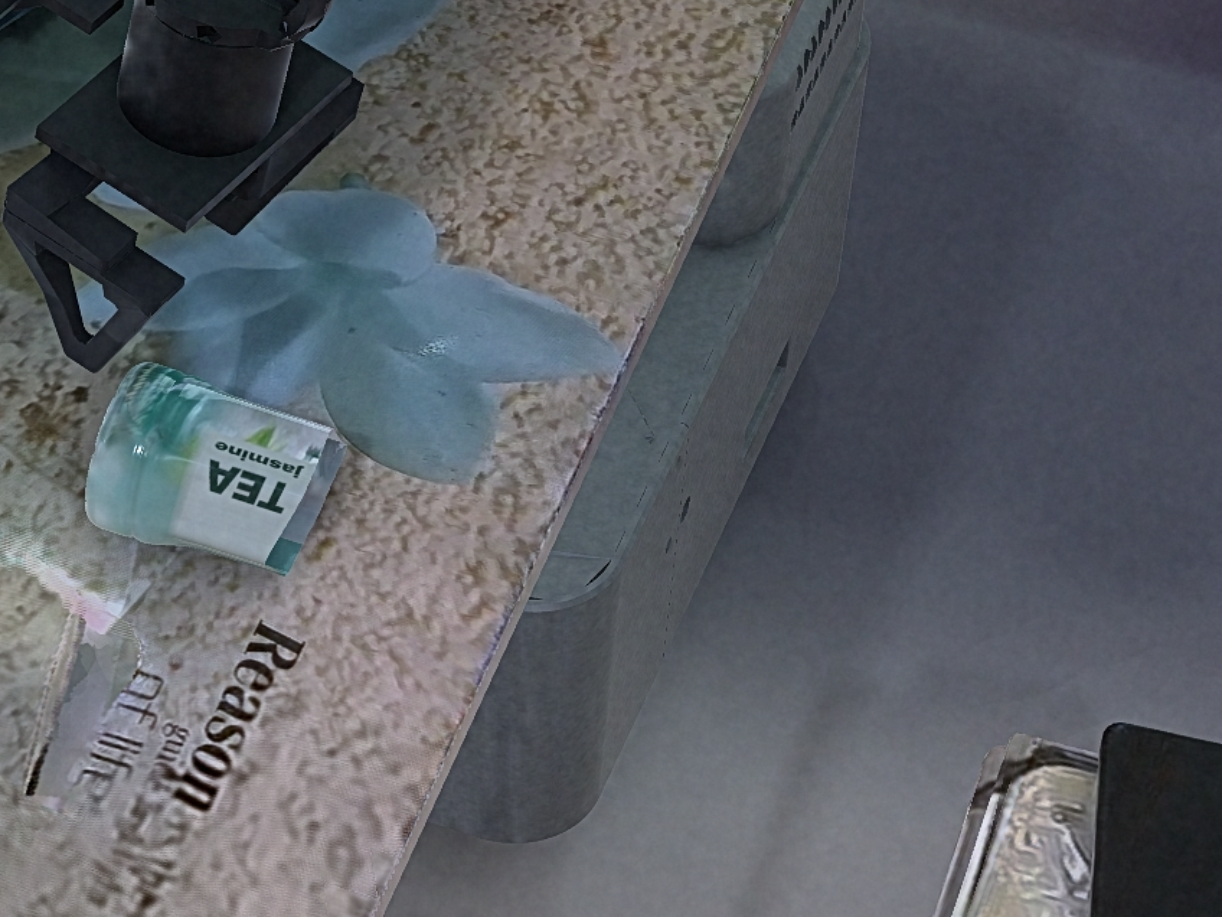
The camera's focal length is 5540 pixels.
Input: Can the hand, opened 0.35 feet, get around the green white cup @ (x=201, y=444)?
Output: yes
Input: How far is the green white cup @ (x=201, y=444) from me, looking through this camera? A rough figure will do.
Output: From the viewpoint of this photo, the green white cup @ (x=201, y=444) is 7 feet away.
